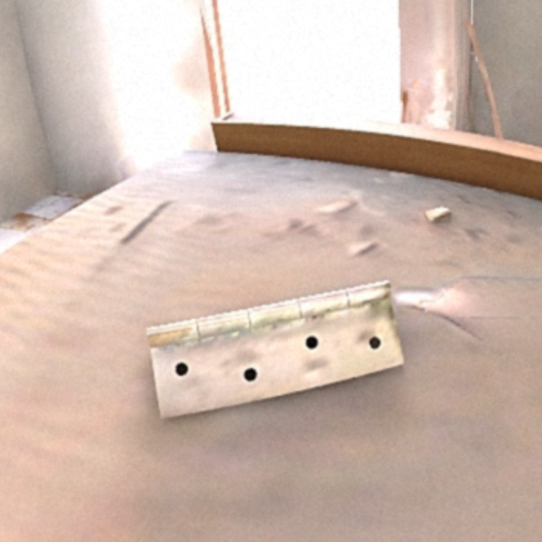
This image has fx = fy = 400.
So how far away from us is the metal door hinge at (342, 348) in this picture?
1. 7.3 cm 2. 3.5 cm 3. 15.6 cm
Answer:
3
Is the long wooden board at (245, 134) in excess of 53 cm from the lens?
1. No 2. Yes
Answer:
1
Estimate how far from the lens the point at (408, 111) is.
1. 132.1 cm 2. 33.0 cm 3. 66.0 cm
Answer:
1
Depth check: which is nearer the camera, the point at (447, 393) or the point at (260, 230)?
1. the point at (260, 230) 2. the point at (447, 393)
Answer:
2
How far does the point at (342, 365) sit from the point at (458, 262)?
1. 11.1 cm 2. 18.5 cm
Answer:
1
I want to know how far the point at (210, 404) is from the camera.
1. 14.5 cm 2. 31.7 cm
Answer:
1
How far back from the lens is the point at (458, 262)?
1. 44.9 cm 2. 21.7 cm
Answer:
2
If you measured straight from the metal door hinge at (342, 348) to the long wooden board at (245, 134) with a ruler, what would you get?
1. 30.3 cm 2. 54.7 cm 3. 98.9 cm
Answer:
1
